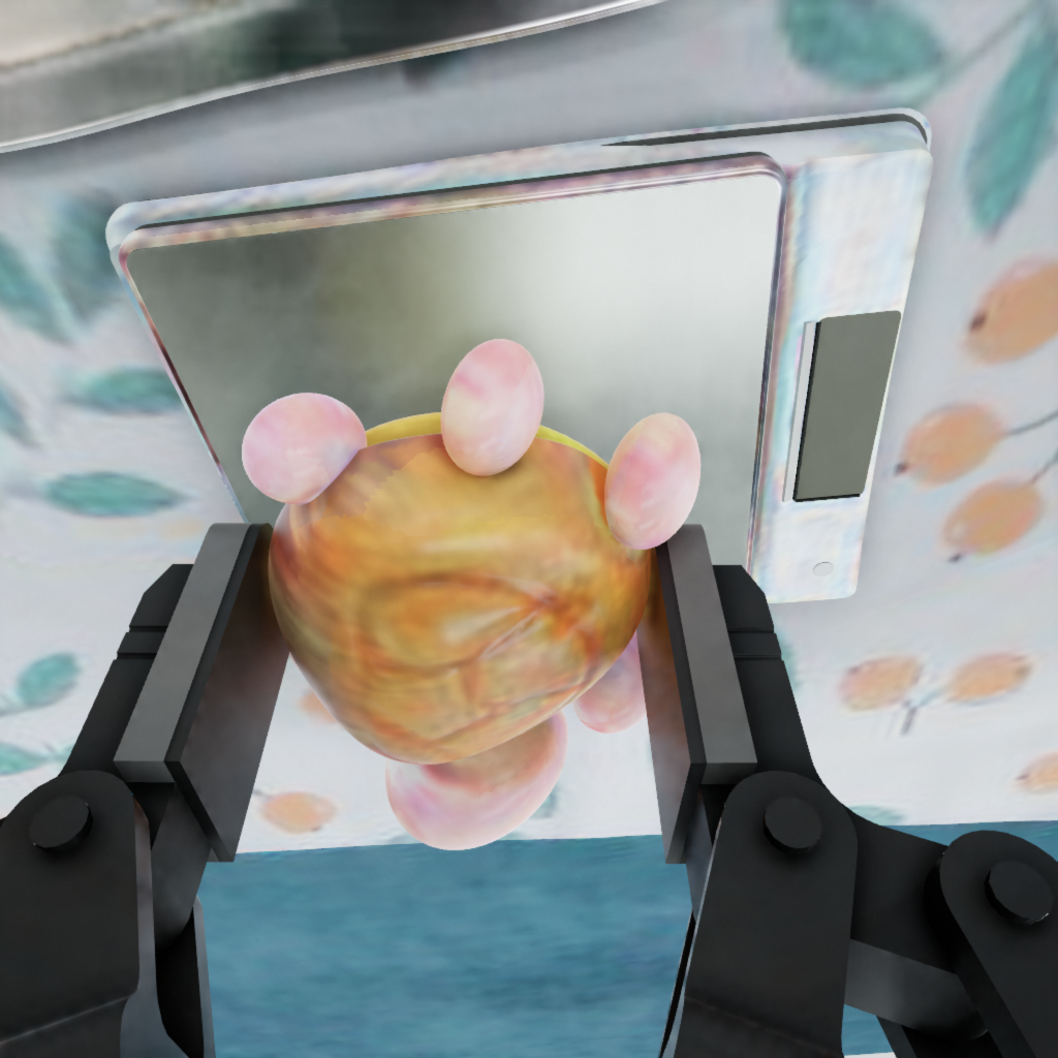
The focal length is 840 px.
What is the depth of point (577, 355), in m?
0.135
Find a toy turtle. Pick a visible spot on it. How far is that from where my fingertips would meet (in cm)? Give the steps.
Where the fingertips would meet: pixel (460, 589), depth ≈ 11.4 cm
Toy turtle: pixel (517, 558), depth ≈ 9.2 cm
Forward = object depth - fingertip depth = 9.2 - 11.4 = -2.2 cm
Right of the fingertips ≈ 0.8 cm
Down from the fingertips ≈ -0.5 cm
Distance = √(forward² + right² + down²) = √((-2.2)² + 0.8² + (-0.5)²) = 2.4 cm
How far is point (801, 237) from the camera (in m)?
0.128
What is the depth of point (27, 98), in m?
0.106
